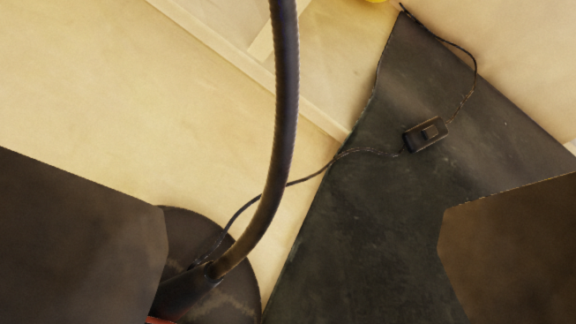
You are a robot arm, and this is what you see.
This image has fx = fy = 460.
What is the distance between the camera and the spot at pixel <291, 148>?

5.8 inches

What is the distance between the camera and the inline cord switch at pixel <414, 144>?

16.5 inches

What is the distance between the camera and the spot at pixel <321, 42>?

17.6 inches

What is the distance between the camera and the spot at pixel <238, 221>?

13.0 inches

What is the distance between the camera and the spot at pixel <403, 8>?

21.6 inches

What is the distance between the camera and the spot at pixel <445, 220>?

3.9 inches

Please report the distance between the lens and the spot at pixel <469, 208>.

3.4 inches

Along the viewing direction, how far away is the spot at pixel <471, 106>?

21.1 inches

